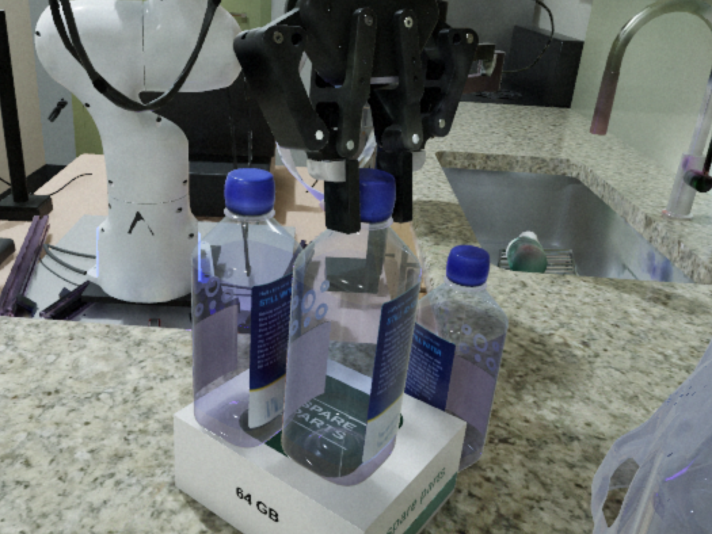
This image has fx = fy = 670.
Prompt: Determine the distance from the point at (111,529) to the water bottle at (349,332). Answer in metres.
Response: roughly 0.243 meters

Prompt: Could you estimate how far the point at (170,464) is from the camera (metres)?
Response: roughly 0.514 meters

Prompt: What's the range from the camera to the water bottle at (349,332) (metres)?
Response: roughly 0.347 meters

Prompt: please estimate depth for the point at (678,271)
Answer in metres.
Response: roughly 1.093 meters

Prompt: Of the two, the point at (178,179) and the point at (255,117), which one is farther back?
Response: the point at (255,117)

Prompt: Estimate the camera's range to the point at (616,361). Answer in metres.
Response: roughly 0.723 meters

